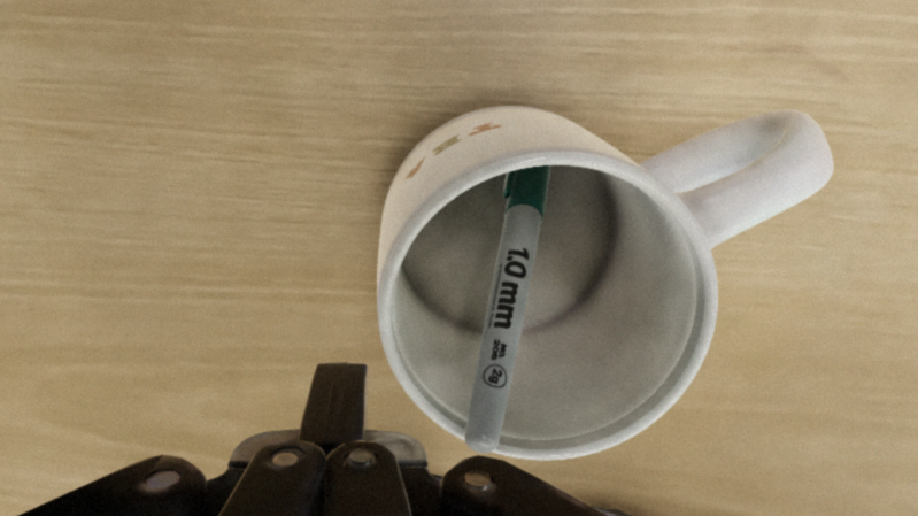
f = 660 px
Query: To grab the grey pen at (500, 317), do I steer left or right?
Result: right
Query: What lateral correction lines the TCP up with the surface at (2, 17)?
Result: 140 mm left
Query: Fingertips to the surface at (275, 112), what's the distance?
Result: 150 mm
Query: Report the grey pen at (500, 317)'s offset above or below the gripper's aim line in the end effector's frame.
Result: 6 mm up
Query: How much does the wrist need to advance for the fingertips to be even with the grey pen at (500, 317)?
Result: 39 mm
